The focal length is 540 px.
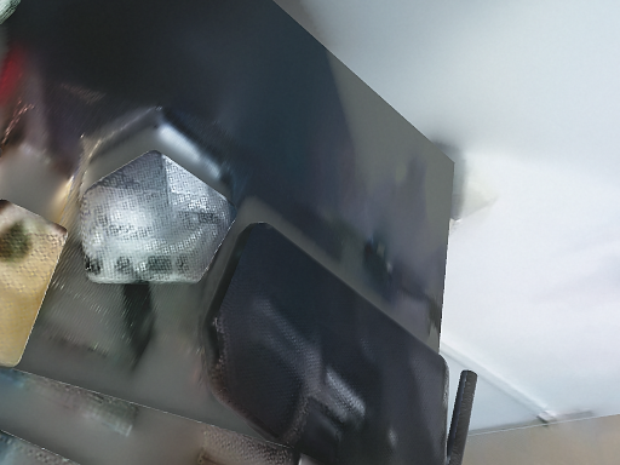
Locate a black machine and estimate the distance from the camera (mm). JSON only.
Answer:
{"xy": [356, 407], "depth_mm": 291}

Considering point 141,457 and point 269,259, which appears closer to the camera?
point 141,457

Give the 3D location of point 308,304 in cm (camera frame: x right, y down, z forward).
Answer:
(-0.1, 3.9, 29.6)

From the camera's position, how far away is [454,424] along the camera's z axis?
0.351m

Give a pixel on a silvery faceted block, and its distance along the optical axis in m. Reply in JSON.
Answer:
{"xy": [154, 208], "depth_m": 0.266}

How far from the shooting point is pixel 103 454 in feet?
0.680

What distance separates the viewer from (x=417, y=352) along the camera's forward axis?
1.109 feet

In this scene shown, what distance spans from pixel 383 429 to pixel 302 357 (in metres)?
0.065

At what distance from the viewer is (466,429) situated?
13.77 inches

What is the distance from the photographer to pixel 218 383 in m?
0.250

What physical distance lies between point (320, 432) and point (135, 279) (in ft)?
0.389

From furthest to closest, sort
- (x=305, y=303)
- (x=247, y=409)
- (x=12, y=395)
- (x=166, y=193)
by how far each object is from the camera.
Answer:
(x=305, y=303), (x=166, y=193), (x=247, y=409), (x=12, y=395)

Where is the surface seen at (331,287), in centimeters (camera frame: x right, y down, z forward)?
(1.2, 3.2, 31.1)

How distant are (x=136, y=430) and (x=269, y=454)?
65 mm

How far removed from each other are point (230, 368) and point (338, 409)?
0.220 ft

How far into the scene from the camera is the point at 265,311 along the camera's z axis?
0.276 metres

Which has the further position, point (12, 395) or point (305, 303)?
point (305, 303)

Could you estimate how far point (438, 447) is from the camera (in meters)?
0.320

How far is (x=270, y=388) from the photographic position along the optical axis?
26.2 centimetres
